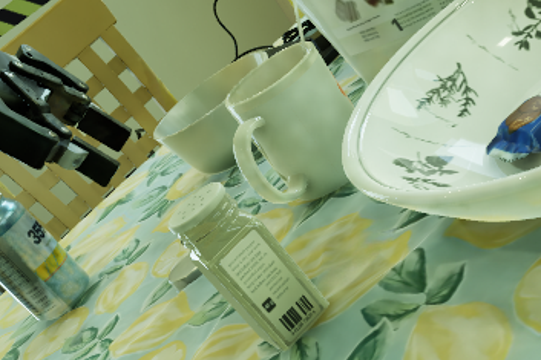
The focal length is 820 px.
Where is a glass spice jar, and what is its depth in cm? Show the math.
Position in the image: (252, 248)
Opposite edges: (188, 199), (307, 330)
Size in the image = √((307 − 188)² + (330 − 199)²) = 177 px
True size ≈ 10.6 cm
Depth = focal length × true size / size in the image = 820 × 10.6 / 177 = 49.1 cm
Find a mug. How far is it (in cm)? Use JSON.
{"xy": [293, 115], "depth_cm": 61.7}
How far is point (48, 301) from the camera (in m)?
0.792
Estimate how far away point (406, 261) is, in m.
0.494
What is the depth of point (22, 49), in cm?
64.3
